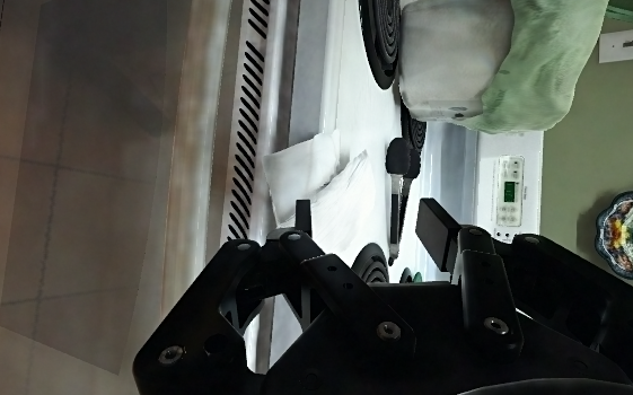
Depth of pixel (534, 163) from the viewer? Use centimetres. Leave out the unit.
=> 68.0
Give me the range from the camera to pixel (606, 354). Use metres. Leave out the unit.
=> 0.081
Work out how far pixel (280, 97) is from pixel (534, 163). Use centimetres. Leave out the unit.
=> 62.9
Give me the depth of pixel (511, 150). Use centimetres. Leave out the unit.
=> 68.8
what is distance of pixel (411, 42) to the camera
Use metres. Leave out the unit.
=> 0.432
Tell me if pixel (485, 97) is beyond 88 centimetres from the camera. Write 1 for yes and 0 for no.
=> 0
